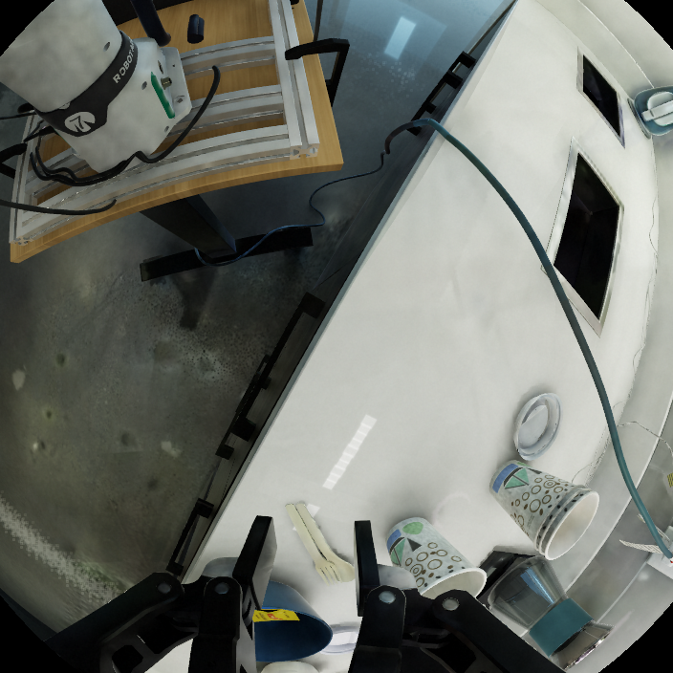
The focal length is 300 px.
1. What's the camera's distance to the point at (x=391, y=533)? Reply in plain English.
29.8 cm from the camera.
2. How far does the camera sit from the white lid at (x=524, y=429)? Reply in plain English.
32.3 cm or so.
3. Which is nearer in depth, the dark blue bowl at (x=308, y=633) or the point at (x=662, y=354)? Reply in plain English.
Closer: the dark blue bowl at (x=308, y=633)
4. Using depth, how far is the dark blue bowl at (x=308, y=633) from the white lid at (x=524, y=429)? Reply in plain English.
40.8 cm
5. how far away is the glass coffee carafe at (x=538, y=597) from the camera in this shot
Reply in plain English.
Around 25.9 cm.
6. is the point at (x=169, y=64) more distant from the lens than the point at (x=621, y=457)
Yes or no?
yes
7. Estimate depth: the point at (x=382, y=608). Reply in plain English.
Looks like 5.9 cm.
